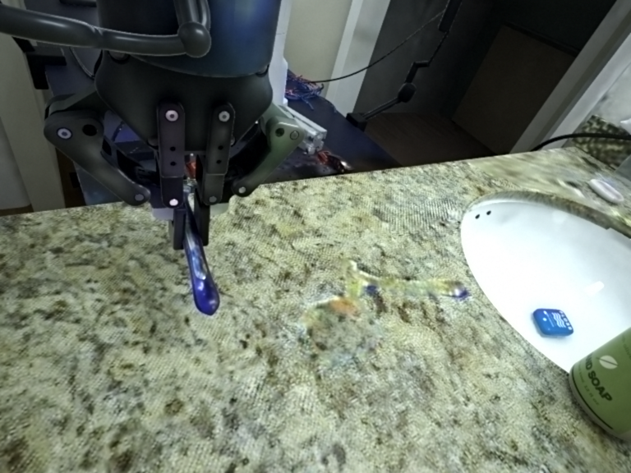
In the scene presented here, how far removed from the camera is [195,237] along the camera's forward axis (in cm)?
23.5

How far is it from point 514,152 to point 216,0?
107.9cm

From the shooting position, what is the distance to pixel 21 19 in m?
0.073

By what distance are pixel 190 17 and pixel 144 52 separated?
0.019m

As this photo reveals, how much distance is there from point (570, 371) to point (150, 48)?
38.7 centimetres

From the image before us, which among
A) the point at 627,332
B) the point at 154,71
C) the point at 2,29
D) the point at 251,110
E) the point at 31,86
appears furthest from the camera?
the point at 31,86

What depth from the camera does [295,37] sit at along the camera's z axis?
67.35 inches

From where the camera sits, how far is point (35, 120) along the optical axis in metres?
1.160

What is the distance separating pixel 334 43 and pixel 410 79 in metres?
0.749

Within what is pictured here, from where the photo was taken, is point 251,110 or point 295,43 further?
point 295,43

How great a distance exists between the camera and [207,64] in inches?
5.52

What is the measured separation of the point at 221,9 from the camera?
129 mm

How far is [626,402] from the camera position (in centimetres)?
26.3

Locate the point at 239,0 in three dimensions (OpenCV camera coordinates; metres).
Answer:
(-0.028, -0.088, 0.130)

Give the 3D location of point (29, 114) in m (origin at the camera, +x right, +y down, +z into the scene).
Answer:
(-0.926, -0.396, 1.142)

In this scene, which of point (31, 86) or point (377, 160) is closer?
point (377, 160)

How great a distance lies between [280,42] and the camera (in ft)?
1.846

